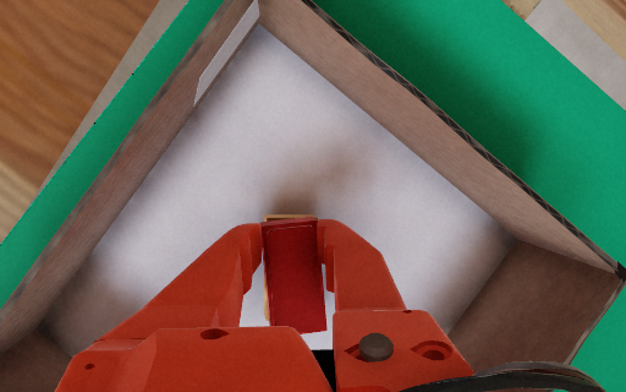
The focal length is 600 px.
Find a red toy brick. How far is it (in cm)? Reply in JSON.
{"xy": [289, 288], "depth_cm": 16.4}
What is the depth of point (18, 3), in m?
0.188
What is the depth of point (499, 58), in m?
0.203
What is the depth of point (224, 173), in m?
0.187
